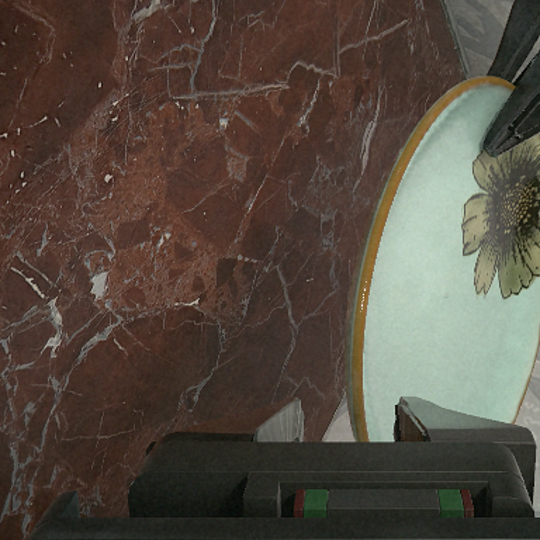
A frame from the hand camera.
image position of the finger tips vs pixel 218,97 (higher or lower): lower
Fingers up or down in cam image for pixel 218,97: up
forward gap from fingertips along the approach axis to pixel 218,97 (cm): 41.1
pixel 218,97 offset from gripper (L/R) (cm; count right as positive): -11.3
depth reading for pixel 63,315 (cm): 50.0
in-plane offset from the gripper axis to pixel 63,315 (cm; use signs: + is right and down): (-20.4, 6.5)
